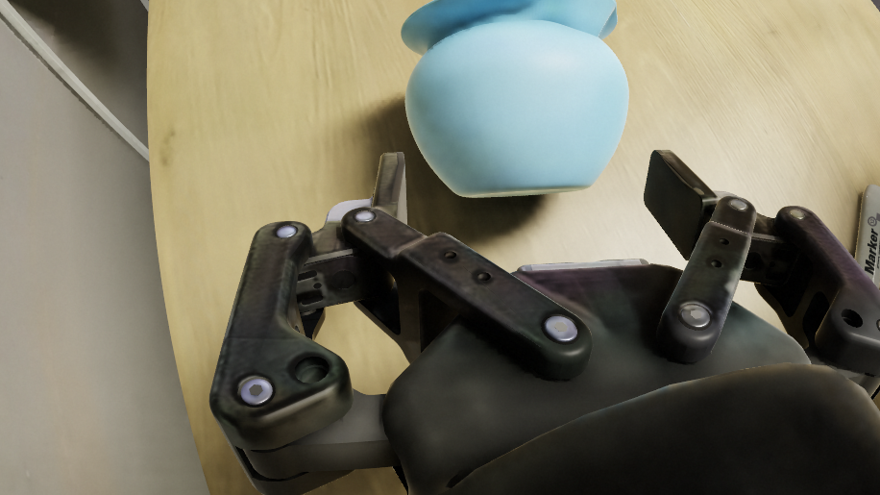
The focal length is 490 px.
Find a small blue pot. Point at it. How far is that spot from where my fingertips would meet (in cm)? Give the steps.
Where the fingertips would meet: at (525, 161), depth: about 17.2 cm
Small blue pot: at (522, 113), depth: about 16.7 cm
Forward = object depth - fingertip depth = 16.7 - 17.2 = -0.5 cm
Right of the fingertips: about -0.2 cm
Down from the fingertips: about -1.6 cm
Distance = sqrt(forward^2 + right^2 + down^2) = sqrt((-0.5)^2 + (-0.2)^2 + (-1.6)^2) = 1.7 cm
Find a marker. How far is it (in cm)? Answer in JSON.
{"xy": [863, 255], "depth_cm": 21.6}
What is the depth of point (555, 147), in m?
0.172
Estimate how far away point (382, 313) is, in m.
0.119
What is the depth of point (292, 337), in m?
0.081
